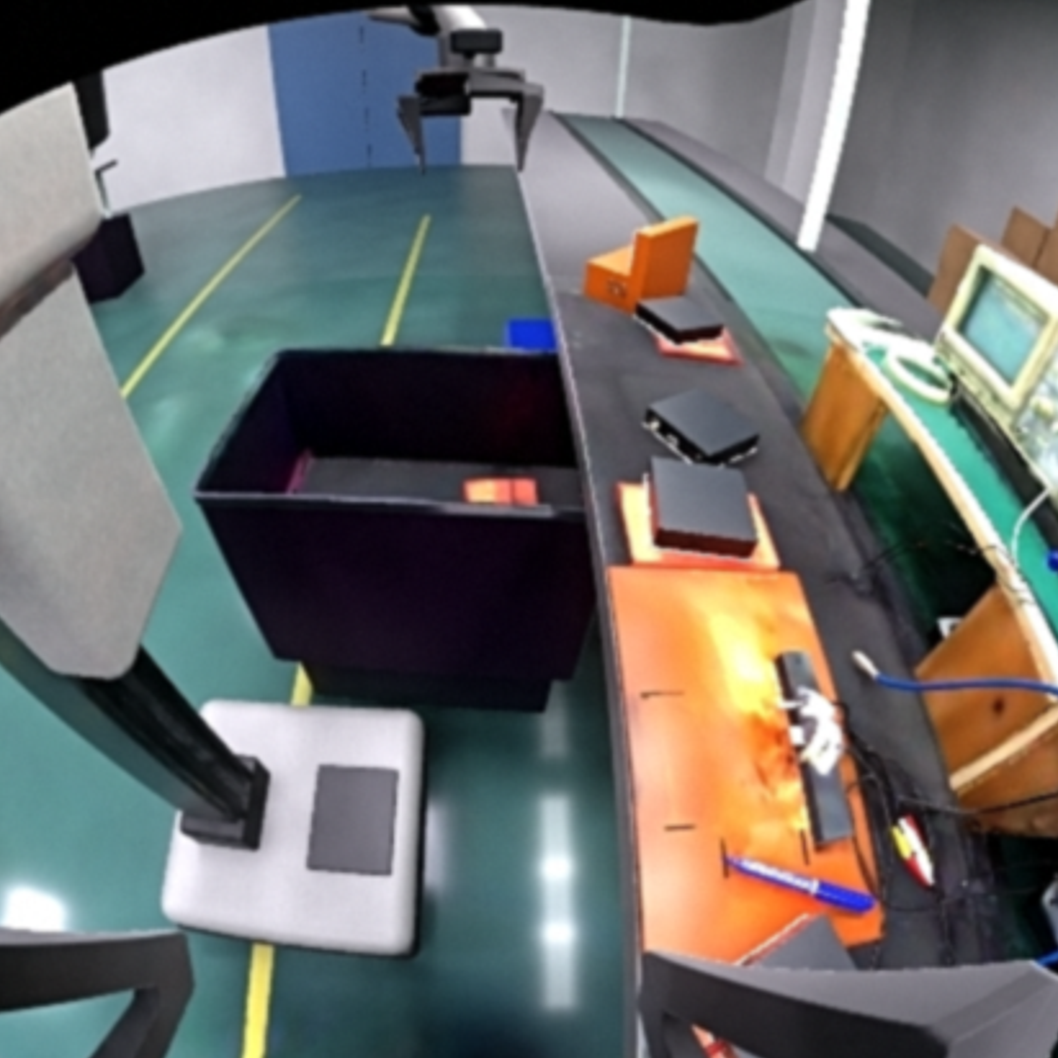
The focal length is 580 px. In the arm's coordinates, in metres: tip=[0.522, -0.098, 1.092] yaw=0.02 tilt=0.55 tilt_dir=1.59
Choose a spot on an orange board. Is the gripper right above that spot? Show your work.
Orange board: pixel (778, 750)
Spot straight below the gripper: (465, 971)
Offset right in the picture: about 0.264 m
Offset up in the picture: about 0.153 m
Picture right, in the arm's axes = (cos(yaw), sin(yaw)) = (cos(0.02), sin(0.02)) = (1.000, 0.020)
Picture up, in the arm's axes = (-sin(yaw), cos(yaw)) = (-0.020, 1.000)
Move = offset right * picture right + offset up * picture up = 0.264 * (1.000, 0.020) + 0.153 * (-0.020, 1.000) = (0.261, 0.158) m
Target = tip + move = (0.522, -0.098) + (0.261, 0.158) = (0.783, 0.060) m
Length of the move = sqrt(0.261^2 + 0.158^2) = 0.305 m
Lined up (within 0.02 m)? 0.305 >= 0.02, so no
